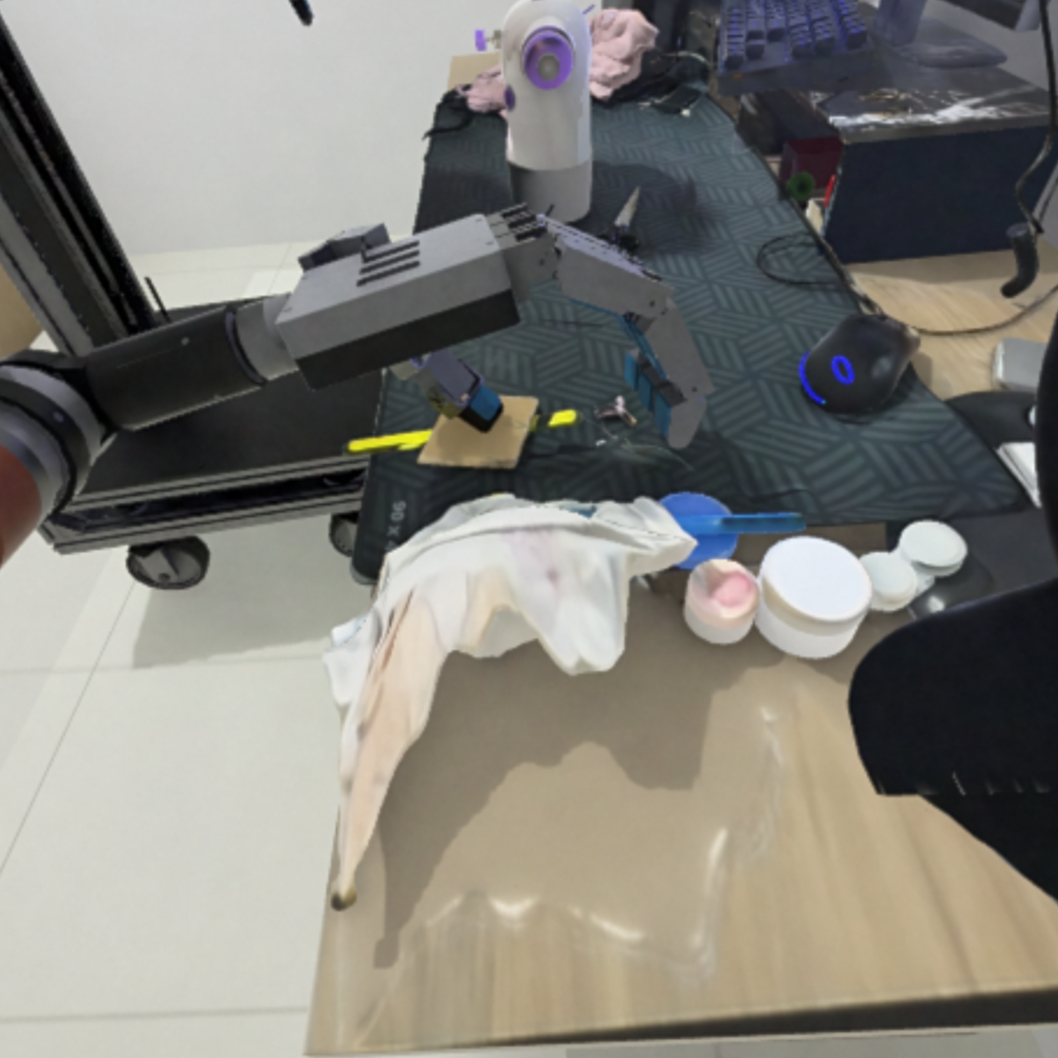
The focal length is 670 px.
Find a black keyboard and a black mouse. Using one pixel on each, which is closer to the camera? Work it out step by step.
Black keyboard: at (812, 12), depth ≈ 64.7 cm
Black mouse: at (863, 383), depth ≈ 45.9 cm
Comparison: 45.9 < 64.7
Closer: black mouse
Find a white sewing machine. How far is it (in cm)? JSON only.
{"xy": [562, 154], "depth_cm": 66.0}
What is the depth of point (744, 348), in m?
0.537
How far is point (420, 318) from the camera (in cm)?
32.2
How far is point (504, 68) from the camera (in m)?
0.631
